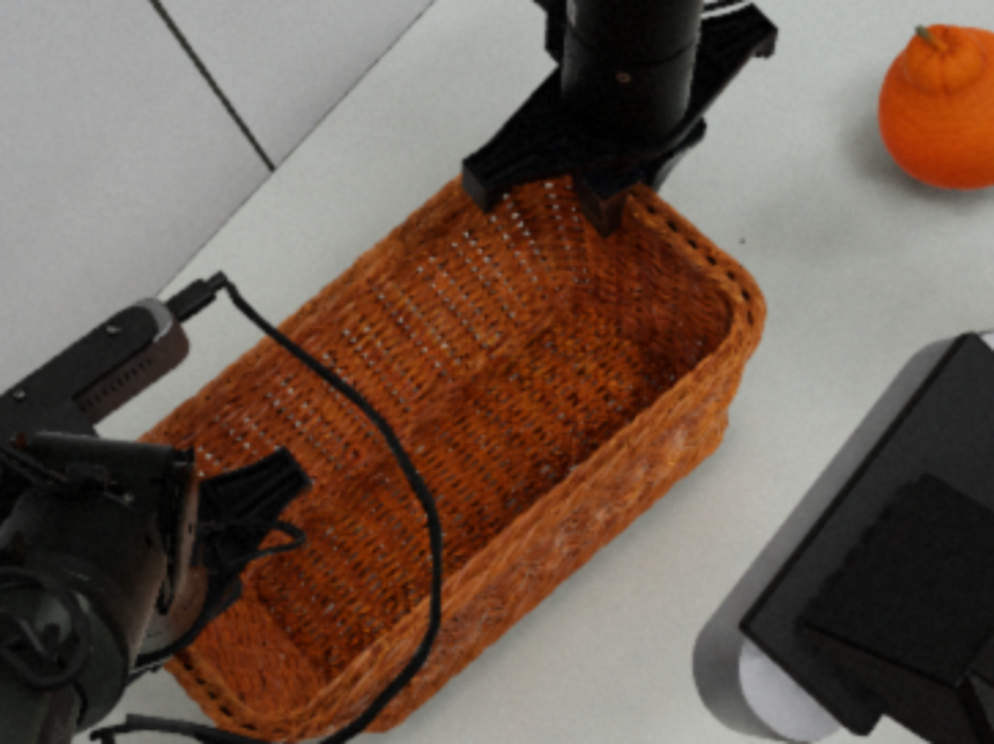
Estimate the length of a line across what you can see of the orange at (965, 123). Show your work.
Real span ≈ 8.2 cm
Opposite edges: (965, 27), (965, 190)
Span in the image = 190 − 27 = 163 px
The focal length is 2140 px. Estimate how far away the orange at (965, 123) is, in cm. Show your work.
Depth = focal length × real span ÷ span in the image = 2140 × 8.2 ÷ 163 = 107.7 cm
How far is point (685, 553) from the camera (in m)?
0.995
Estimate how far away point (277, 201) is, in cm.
122.1
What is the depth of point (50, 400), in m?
0.864
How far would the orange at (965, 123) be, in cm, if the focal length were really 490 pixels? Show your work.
Depth = focal length × real span ÷ span in the image = 490 × 8.2 ÷ 163 = 24.7 cm
